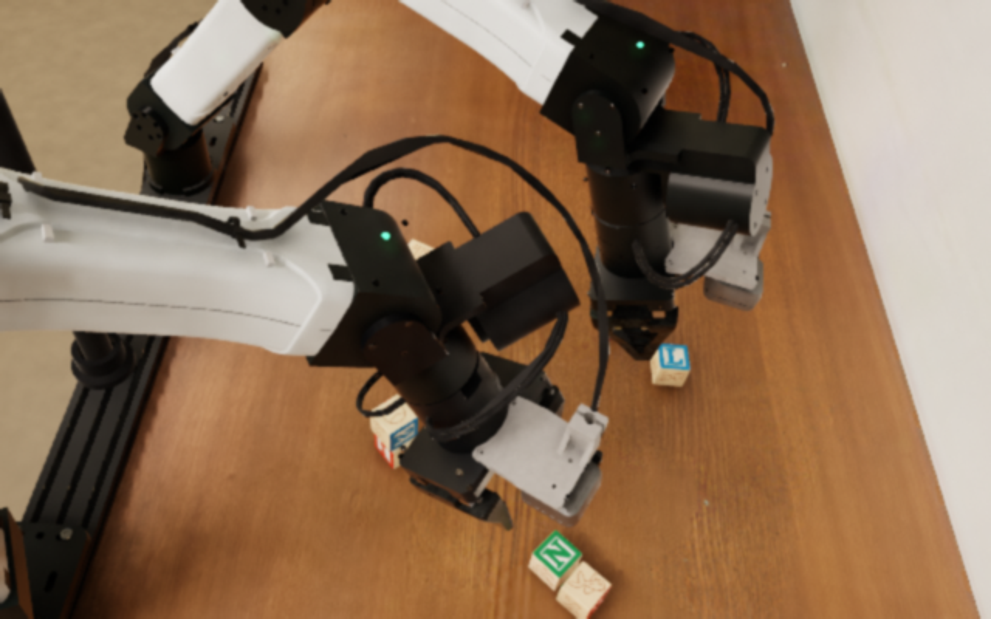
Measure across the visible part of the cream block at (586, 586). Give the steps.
Physical span: about 3.8 cm
Edges: (568, 609), (597, 574)
Apparent span = sqrt((597 - 568)^2 + (609 - 574)^2) = 45 px
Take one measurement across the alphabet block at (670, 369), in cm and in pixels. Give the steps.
Physical span: about 4.1 cm
Edges: (670, 343), (670, 385)
Apparent span = 385 - 343 = 42 px
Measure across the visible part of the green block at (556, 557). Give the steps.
Physical span: about 3.9 cm
Edges: (539, 577), (570, 543)
Apparent span = sqrt((570 - 539)^2 + (577 - 543)^2) = 46 px
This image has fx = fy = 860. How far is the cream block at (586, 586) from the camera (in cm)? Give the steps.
Depth = focal length * physical span / apparent span = 860 * 3.8 / 45 = 72.6 cm
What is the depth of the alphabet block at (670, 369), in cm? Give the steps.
Depth = focal length * physical span / apparent span = 860 * 4.1 / 42 = 84.0 cm
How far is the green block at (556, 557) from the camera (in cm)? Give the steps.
Depth = focal length * physical span / apparent span = 860 * 3.9 / 46 = 72.9 cm
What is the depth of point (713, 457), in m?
0.805
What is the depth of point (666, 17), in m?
1.237
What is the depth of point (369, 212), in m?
0.464
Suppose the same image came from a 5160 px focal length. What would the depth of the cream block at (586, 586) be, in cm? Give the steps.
Depth = focal length * physical span / apparent span = 5160 * 3.8 / 45 = 435.7 cm
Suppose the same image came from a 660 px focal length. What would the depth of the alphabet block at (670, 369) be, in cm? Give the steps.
Depth = focal length * physical span / apparent span = 660 * 4.1 / 42 = 64.4 cm
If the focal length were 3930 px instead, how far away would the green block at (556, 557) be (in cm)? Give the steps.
Depth = focal length * physical span / apparent span = 3930 * 3.9 / 46 = 333.2 cm
